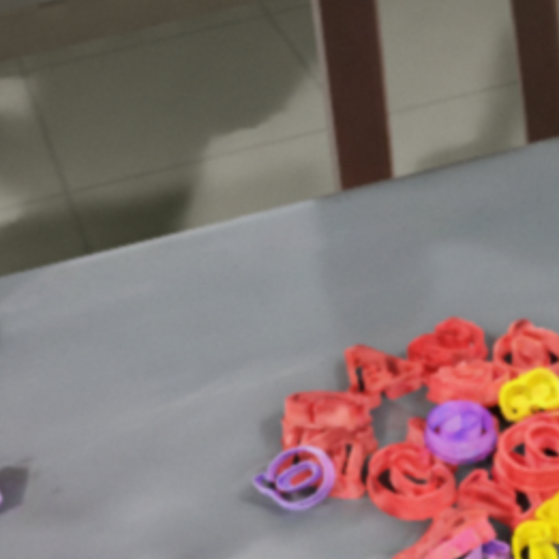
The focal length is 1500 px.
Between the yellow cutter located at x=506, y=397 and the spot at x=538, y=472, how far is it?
The spot at x=538, y=472 and the yellow cutter located at x=506, y=397 sit about 5.4 centimetres from each other.

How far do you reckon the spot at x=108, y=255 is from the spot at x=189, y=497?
The real-world distance between the spot at x=108, y=255 and the spot at x=189, y=497 is approximately 18.1 centimetres.

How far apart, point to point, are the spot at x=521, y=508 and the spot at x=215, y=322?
Between the spot at x=521, y=508 and the spot at x=215, y=322, the distance is 17.6 centimetres.

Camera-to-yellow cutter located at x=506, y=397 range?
The estimated depth of the yellow cutter located at x=506, y=397 from the camera is 57.6 centimetres.

